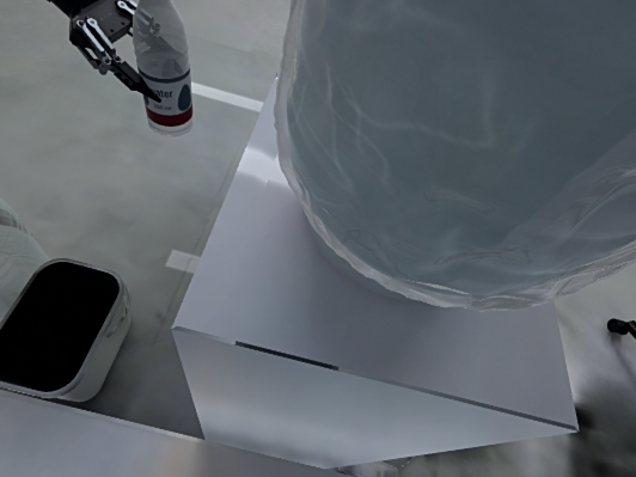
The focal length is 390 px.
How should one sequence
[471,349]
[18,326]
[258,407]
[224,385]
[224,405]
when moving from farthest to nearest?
[18,326] → [224,405] → [258,407] → [224,385] → [471,349]

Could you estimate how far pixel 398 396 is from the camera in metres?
0.300

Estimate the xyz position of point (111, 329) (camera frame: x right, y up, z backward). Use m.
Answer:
(-0.472, -0.208, -0.894)

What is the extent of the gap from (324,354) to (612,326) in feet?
4.894

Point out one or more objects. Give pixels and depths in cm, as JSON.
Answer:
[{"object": "waste bucket", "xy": [31, 352], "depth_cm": 90.4}, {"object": "water bottle", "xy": [154, 47], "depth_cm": 42.8}]

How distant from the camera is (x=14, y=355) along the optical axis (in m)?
0.851

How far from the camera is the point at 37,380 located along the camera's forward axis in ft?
3.097

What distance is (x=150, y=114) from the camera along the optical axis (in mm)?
518

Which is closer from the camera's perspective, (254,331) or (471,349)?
(254,331)

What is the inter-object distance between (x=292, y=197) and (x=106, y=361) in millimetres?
842

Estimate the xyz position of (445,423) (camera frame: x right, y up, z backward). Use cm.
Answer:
(10.9, -15.8, -34.6)

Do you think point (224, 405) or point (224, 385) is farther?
point (224, 405)

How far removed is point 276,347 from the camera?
0.899ft

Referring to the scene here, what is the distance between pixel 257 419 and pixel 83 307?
2.520 ft

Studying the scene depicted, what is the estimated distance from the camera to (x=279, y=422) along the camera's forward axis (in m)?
0.512

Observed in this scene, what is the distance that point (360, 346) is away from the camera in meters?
0.287

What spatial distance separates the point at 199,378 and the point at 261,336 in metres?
0.144

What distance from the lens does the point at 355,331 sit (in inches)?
11.50
